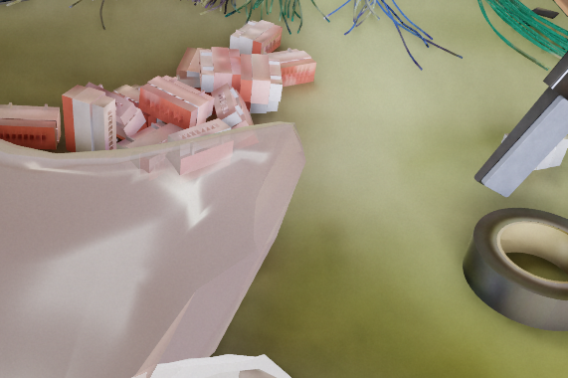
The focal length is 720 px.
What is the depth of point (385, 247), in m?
0.32
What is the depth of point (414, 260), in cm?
31.1
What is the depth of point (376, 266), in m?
0.30
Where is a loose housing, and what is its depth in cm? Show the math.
Pixel: (189, 111)
Edge pixels: (142, 86), (208, 117)
Span in the image = sqrt((208 - 142)^2 + (117 - 86)^2) = 73 px
Physical span: about 3.5 cm
Depth = focal length * physical span / span in the image = 720 * 3.5 / 73 = 34.5 cm
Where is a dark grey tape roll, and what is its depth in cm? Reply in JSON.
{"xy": [539, 232], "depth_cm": 31.3}
